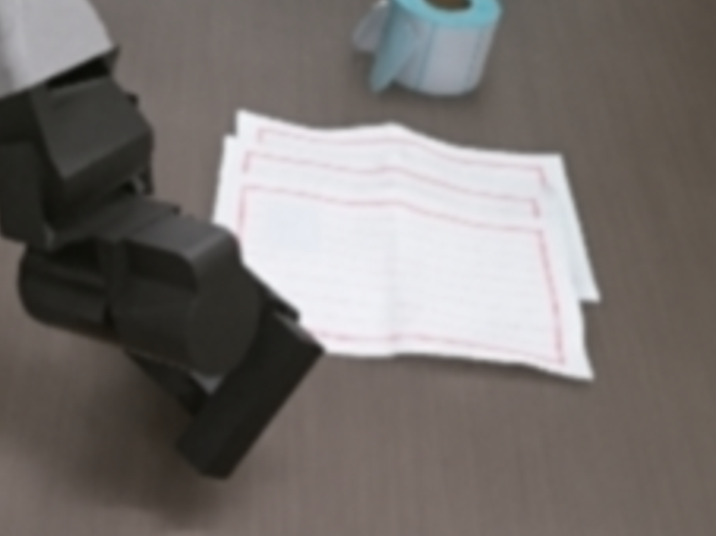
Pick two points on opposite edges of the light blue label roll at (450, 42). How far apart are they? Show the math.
Actual span ≈ 8.5 cm
Edges: (385, 26), (488, 51)
Apparent span = sqrt((488 - 385)^2 + (51 - 26)^2) = 106 px
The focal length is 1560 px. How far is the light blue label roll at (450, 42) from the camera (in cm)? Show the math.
Distance = focal length * actual span / apparent span = 1560 * 8.5 / 106 = 125.1 cm
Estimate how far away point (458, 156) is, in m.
1.19
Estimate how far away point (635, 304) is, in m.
1.08
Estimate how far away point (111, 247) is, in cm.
75.4
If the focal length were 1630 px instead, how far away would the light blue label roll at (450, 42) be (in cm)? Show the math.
Distance = focal length * actual span / apparent span = 1630 * 8.5 / 106 = 130.7 cm
